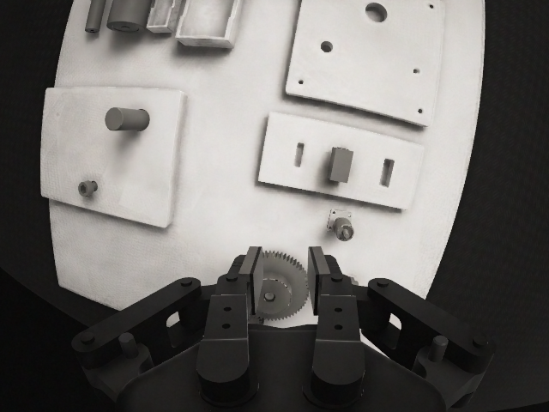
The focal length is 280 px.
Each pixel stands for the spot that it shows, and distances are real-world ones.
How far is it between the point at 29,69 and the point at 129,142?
187 millimetres

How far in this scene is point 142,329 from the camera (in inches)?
3.20

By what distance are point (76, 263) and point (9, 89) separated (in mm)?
227

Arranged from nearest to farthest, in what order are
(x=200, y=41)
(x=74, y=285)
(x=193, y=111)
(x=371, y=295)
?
(x=371, y=295) < (x=200, y=41) < (x=193, y=111) < (x=74, y=285)

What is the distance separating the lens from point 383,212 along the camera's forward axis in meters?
0.209

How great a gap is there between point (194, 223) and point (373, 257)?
0.149 metres

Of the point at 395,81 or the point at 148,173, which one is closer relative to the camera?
the point at 395,81

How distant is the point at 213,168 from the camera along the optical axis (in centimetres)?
21.0

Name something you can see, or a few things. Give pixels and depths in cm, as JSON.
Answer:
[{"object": "small gray peg", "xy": [89, 188], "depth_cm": 19.4}, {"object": "gray thin rod", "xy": [94, 9], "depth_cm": 16.9}]

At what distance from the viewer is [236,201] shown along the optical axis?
215 millimetres

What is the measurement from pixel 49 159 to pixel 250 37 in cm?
21.1

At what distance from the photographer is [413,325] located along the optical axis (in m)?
0.082

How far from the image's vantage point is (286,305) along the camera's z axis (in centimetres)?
21.2

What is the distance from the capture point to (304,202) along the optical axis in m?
0.212

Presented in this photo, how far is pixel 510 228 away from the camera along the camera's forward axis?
210mm

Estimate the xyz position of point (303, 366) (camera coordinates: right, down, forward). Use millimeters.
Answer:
(8, 42, 66)

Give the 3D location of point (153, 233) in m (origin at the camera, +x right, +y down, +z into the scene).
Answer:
(-0.104, 0.024, 0.228)

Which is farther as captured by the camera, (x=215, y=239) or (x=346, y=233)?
(x=215, y=239)
